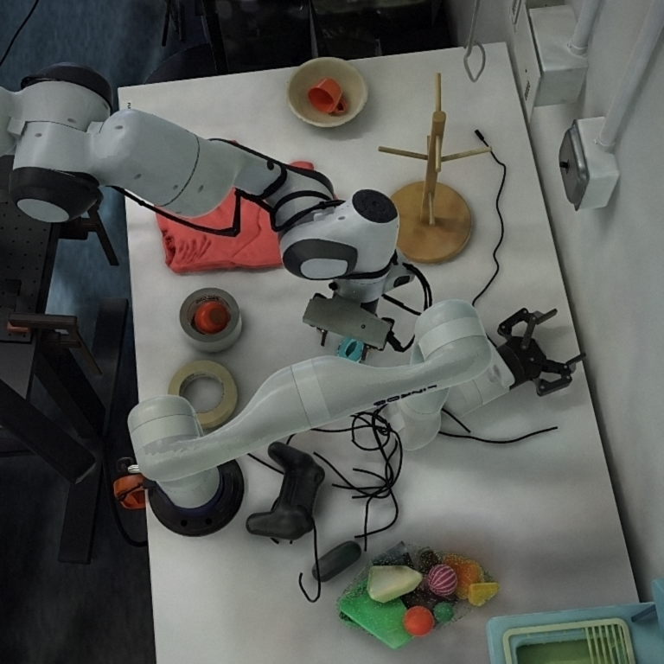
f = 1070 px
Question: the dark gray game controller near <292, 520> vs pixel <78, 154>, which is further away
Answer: The dark gray game controller near <292, 520>

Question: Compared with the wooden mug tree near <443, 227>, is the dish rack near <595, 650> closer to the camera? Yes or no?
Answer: Yes

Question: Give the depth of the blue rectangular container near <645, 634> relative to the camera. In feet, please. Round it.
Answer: 5 ft

